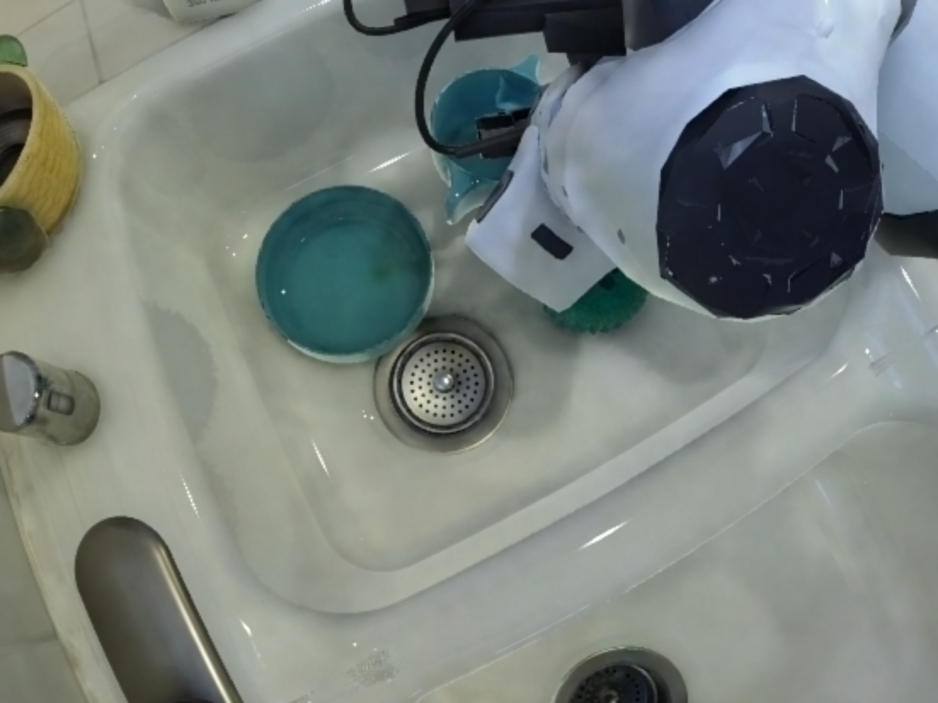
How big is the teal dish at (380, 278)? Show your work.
True size ≈ 15.0 cm
Opposite edges: (255, 274), (434, 274)
Apparent size = 434 − 255 = 179 px
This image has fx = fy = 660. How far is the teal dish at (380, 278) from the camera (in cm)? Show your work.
Distance from the camera = focal length × true size / apparent size = 660 × 15.0 / 179 = 55.3 cm
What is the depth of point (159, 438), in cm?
33.4
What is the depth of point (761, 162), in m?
0.150
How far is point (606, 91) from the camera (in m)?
0.210
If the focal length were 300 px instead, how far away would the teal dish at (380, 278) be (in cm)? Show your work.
Distance from the camera = focal length × true size / apparent size = 300 × 15.0 / 179 = 25.1 cm
